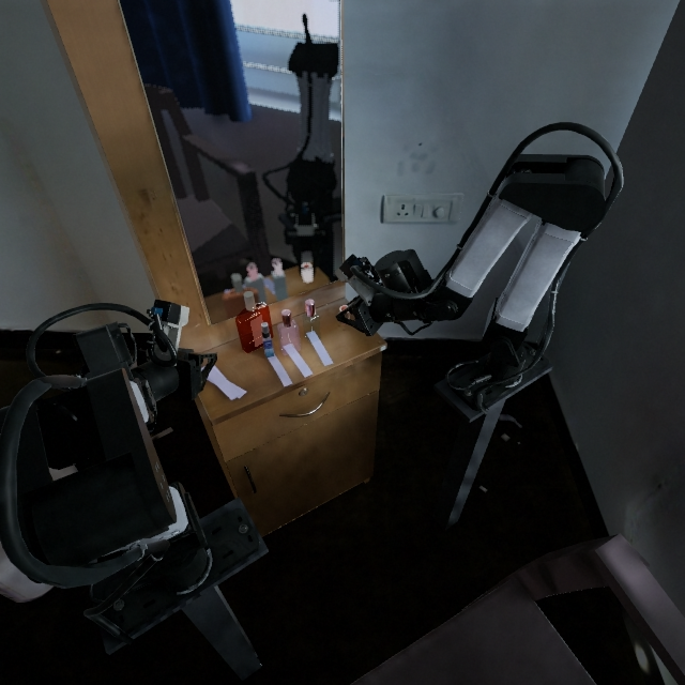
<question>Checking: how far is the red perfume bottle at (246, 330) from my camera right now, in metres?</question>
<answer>0.900 m</answer>
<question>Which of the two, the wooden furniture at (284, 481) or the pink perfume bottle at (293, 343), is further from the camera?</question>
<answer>the wooden furniture</answer>
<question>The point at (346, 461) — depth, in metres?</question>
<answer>1.231 m</answer>
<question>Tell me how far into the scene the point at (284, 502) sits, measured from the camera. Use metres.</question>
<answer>1.195 m</answer>
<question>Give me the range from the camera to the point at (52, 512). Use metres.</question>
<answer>0.303 m</answer>
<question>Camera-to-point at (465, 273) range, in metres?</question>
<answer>0.730 m</answer>
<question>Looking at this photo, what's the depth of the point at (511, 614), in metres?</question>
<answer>0.793 m</answer>
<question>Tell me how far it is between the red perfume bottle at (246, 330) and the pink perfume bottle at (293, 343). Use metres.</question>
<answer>0.094 m</answer>
